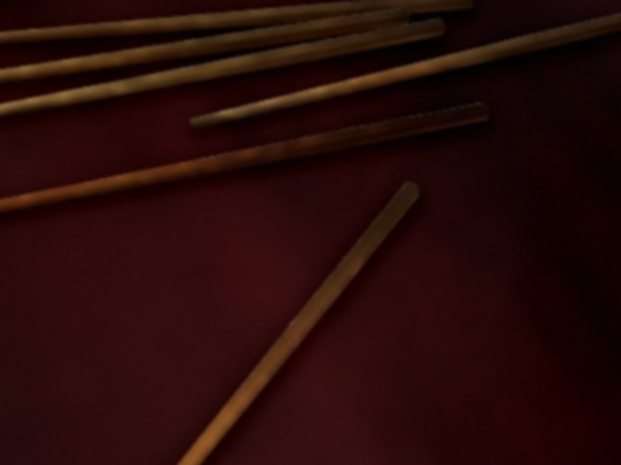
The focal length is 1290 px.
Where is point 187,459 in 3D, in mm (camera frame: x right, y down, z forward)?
(-41, 76, 434)

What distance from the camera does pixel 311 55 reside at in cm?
57.8

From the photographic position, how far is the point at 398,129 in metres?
0.549

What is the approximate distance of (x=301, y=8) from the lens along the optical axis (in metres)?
0.595

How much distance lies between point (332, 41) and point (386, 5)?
0.039 metres

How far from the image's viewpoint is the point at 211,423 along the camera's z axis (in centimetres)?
44.5

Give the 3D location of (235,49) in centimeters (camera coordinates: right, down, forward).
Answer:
(-3.3, -8.2, 58.0)

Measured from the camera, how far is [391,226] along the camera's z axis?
1.685ft

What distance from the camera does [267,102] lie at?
1.818ft

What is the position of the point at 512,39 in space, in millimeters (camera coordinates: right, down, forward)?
(94, -90, 596)

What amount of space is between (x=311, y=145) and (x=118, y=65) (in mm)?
94

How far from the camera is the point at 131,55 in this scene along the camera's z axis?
565mm

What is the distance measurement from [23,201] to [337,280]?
12.4 centimetres

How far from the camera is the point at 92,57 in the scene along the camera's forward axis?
562 millimetres

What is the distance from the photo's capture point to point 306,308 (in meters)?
0.480
